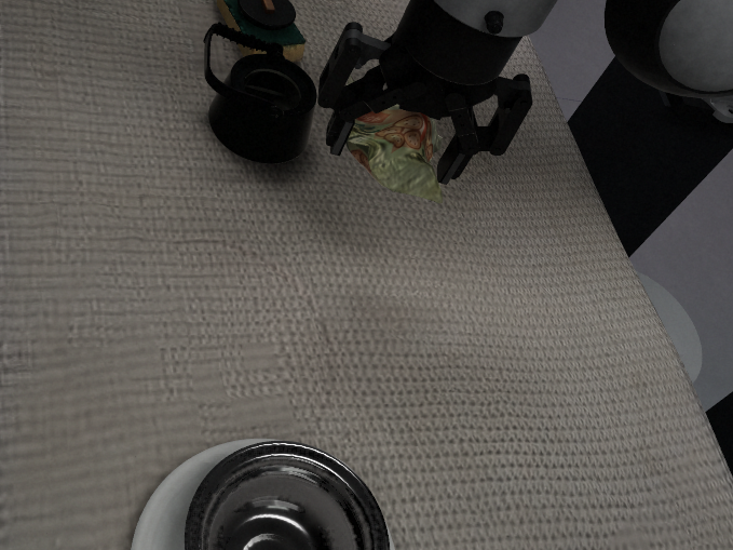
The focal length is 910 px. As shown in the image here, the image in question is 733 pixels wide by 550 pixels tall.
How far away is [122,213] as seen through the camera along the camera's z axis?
731 mm

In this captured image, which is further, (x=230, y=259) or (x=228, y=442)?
(x=230, y=259)

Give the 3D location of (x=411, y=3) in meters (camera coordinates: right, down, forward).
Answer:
(0.029, -0.172, 0.570)

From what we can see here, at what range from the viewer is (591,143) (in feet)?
4.117

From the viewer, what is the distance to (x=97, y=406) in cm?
63.1

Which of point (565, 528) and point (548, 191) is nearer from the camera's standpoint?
point (565, 528)

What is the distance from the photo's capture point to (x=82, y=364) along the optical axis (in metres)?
0.645

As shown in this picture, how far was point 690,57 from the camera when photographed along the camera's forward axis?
1.402 feet

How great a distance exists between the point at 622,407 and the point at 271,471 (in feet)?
1.118

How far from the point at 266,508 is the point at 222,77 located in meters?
0.425

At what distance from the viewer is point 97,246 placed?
0.704m

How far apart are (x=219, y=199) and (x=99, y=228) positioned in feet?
0.352

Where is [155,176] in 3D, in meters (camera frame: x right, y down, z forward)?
(-0.177, -0.083, 0.765)

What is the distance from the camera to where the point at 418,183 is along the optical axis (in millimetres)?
657

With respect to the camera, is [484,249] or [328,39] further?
[328,39]

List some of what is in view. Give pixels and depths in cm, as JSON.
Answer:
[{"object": "black kettle", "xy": [259, 119], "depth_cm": 78.0}, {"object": "kettle lid", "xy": [250, 0], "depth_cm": 88.5}]

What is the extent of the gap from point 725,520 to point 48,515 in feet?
1.757

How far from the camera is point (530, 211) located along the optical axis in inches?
35.68
